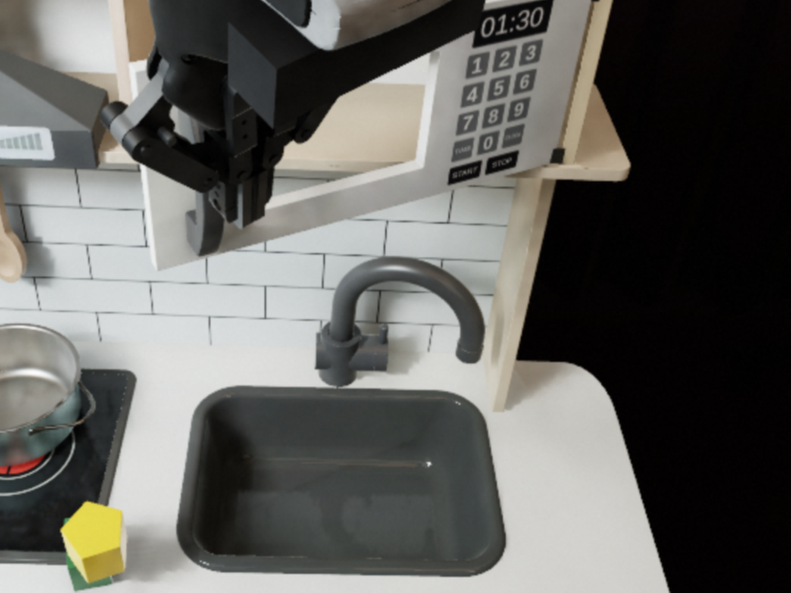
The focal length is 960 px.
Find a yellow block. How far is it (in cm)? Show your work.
Pixel: (100, 551)
Edges: (85, 503), (109, 576)
Size in pixels = √((109 − 85)² + (576 − 503)²) = 77 px
Real size ≈ 5.3 cm
Distance = focal length × real size / size in pixels = 960 × 5.3 / 77 = 66.1 cm
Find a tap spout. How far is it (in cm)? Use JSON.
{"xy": [346, 320], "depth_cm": 78.5}
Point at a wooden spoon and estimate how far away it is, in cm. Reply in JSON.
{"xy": [9, 250], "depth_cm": 76.5}
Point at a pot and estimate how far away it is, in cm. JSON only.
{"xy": [12, 409], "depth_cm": 78.7}
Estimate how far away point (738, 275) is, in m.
1.707
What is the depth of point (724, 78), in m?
1.474
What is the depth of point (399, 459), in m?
0.839
